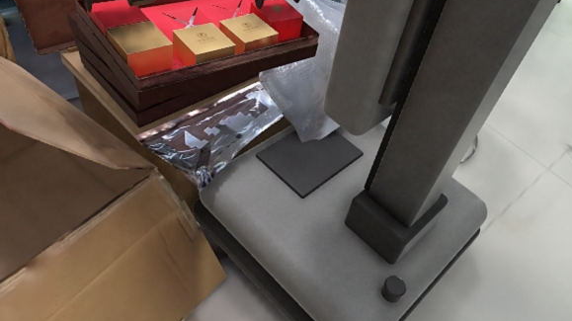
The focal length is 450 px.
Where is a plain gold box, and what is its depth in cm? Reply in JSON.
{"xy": [150, 56], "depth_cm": 76.7}
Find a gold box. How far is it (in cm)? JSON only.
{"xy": [190, 41], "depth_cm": 79.5}
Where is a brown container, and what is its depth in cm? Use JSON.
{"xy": [276, 57], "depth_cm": 89.5}
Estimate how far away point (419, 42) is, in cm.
63.5
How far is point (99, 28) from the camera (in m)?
0.79
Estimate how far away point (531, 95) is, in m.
1.65
